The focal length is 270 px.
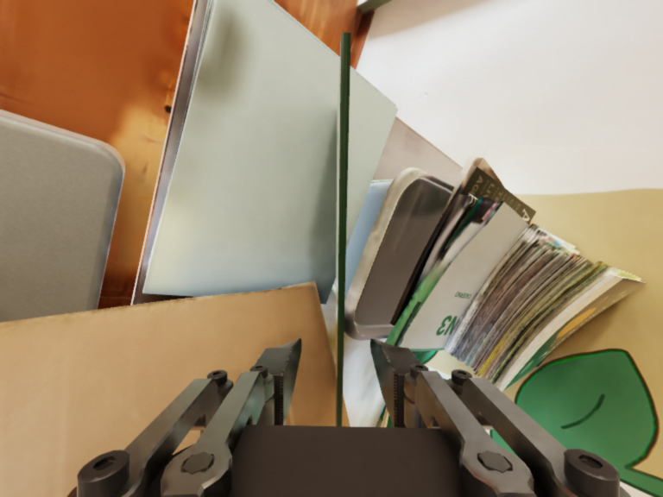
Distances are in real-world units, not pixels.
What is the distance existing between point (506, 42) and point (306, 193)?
2.225 ft

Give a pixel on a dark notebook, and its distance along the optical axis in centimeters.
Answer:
(460, 210), 28.9 centimeters

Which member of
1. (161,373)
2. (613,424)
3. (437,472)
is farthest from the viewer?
(613,424)

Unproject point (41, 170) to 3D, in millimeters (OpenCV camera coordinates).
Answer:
(-567, -153, 518)

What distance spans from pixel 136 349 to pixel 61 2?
2.987 feet

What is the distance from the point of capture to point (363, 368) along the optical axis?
0.577 m

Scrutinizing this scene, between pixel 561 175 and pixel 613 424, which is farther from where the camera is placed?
pixel 561 175

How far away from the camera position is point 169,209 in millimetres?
219

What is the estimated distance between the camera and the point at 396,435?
6.3 cm

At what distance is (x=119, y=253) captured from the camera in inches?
33.34

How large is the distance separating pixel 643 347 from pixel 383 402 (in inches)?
19.93

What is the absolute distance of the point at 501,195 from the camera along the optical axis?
1.187 feet

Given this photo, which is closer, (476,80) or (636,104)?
(636,104)

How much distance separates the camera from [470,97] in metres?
0.654

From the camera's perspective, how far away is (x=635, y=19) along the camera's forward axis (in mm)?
452

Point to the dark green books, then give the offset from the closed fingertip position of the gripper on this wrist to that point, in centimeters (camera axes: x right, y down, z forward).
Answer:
[343, 125], offset (0.1, -9.8, -6.8)

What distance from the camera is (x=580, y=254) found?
1.500 ft

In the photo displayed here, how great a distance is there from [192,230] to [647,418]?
0.643 metres

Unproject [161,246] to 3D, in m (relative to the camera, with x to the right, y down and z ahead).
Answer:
(-0.144, -0.002, 0.224)
